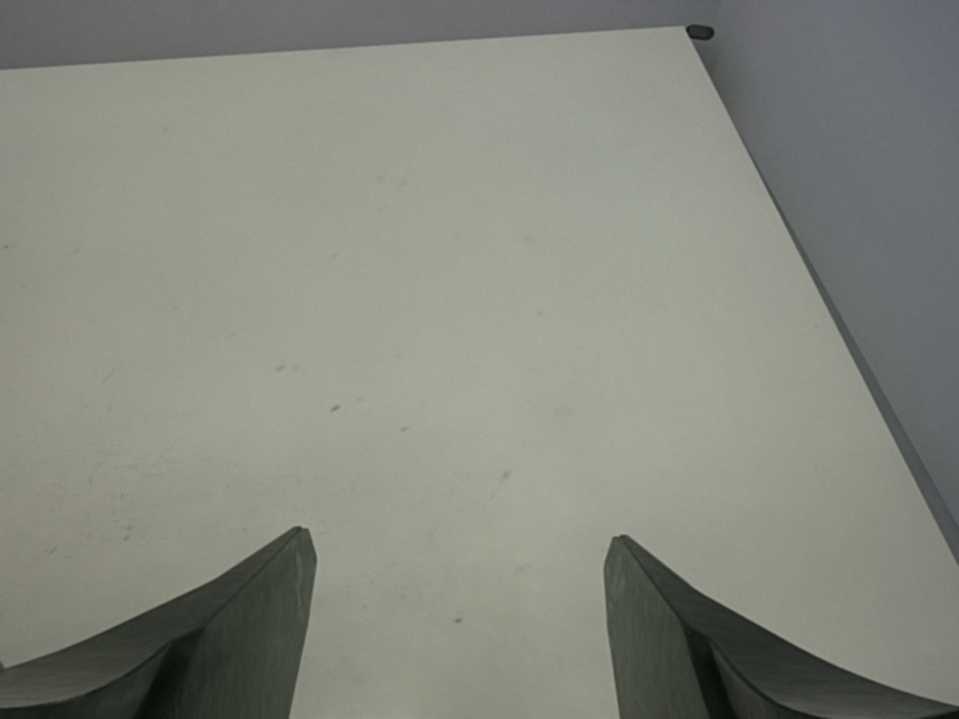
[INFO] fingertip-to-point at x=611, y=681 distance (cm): 24.5
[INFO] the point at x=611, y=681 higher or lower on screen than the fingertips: lower
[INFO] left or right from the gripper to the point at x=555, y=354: right
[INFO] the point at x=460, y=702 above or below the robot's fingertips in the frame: below
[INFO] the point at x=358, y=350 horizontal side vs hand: left
